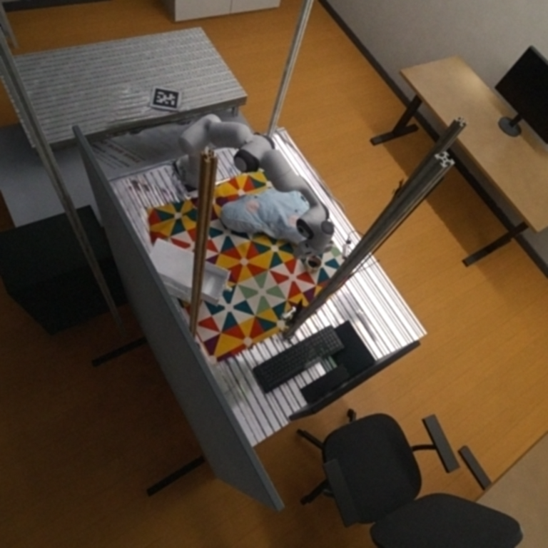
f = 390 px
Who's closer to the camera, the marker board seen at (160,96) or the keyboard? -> The keyboard.
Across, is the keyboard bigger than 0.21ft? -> Yes.
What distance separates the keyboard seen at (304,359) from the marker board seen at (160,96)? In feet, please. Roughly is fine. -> Approx. 6ft.
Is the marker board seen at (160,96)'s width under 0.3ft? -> No.
